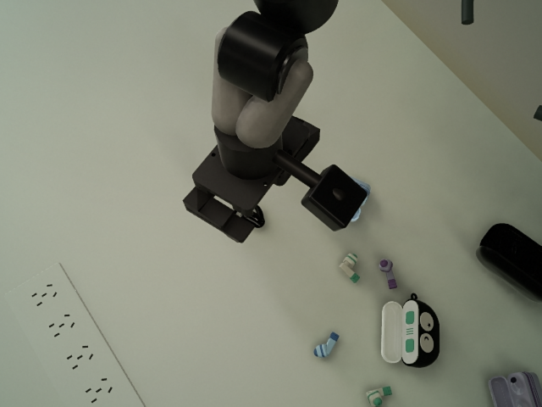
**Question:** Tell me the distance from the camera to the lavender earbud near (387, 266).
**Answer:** 658 millimeters

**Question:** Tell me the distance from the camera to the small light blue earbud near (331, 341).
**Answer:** 628 millimeters

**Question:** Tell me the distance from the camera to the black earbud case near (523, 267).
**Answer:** 668 millimeters

